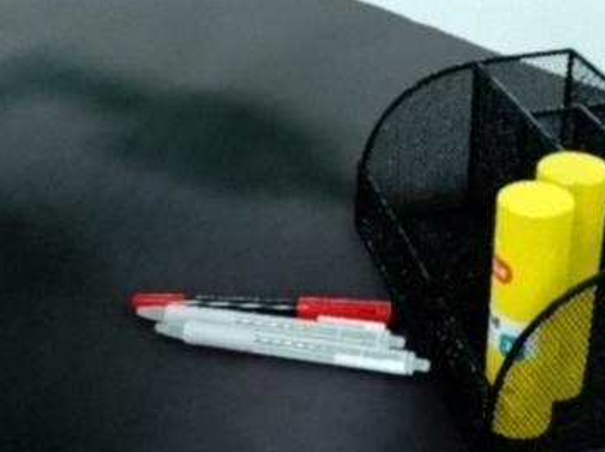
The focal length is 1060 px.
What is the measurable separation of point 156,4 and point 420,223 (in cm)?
48.8

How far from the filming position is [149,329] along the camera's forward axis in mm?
572

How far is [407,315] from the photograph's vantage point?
56.9 centimetres

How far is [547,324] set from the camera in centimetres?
45.3

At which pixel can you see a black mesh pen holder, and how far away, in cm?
(367, 189), 62.8 cm

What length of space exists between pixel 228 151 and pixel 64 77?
0.684ft

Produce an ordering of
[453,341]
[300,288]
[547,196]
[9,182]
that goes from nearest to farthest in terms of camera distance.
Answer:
[547,196] → [453,341] → [300,288] → [9,182]

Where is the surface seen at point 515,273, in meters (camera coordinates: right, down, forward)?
(0.088, 0.019, 0.442)

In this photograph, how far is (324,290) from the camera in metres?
0.60

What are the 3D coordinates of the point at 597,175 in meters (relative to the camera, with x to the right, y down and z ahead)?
(0.124, -0.021, 0.453)

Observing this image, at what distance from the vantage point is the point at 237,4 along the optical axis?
1.03 metres

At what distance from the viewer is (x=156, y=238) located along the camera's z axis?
654 mm

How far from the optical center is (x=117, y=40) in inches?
37.71

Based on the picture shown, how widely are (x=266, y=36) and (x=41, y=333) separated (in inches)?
17.91

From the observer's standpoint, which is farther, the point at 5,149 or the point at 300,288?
the point at 5,149

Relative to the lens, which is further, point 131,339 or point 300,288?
point 300,288

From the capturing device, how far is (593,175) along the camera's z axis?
1.486ft

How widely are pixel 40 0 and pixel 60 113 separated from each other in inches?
11.36
